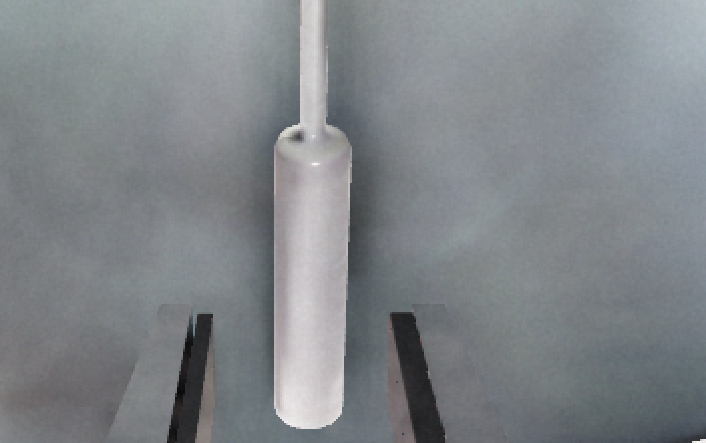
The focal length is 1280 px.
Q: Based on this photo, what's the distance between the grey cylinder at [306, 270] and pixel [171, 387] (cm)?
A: 4.3 cm
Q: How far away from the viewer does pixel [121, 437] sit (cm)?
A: 12.9 cm
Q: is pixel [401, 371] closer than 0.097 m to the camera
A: No
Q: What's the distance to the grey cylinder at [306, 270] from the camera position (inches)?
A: 7.1 in
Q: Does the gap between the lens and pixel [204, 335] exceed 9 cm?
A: Yes
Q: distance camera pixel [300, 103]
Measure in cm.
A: 17.1 cm
